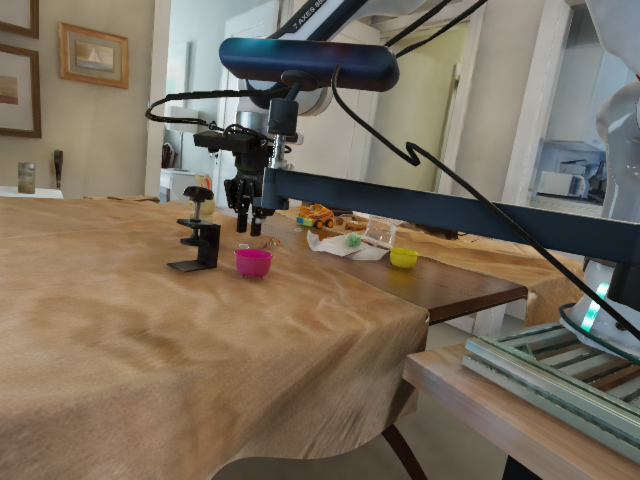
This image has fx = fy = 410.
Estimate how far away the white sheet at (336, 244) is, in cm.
94.6
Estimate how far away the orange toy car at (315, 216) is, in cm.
129.6
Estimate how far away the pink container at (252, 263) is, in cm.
63.3
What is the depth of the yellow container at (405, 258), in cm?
83.5
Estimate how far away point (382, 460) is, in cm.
135.6
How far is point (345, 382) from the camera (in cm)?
48.7
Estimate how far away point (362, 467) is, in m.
1.31
